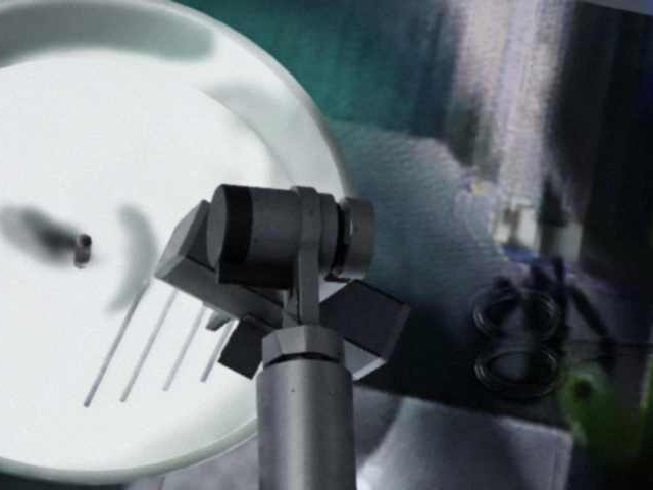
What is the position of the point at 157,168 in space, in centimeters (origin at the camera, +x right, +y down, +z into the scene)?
(-12.8, -5.8, 238.8)

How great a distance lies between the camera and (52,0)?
7.798ft

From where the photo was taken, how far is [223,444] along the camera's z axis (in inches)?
87.84

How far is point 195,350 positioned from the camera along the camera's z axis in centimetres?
232.5

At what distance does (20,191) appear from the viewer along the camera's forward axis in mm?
2366

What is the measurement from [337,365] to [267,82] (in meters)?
0.50

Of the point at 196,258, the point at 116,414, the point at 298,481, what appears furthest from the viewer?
the point at 116,414

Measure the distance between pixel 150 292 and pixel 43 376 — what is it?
0.10 meters

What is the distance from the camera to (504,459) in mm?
2359

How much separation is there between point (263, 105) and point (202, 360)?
208 mm

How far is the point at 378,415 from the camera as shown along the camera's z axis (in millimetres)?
2362

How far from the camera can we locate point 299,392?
190.8 centimetres

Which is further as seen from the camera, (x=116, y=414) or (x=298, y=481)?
(x=116, y=414)

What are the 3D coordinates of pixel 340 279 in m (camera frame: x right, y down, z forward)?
(0.009, 0.022, 2.023)

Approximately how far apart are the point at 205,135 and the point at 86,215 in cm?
11.6

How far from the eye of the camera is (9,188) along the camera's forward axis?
2366mm

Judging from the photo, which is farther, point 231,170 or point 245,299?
point 231,170
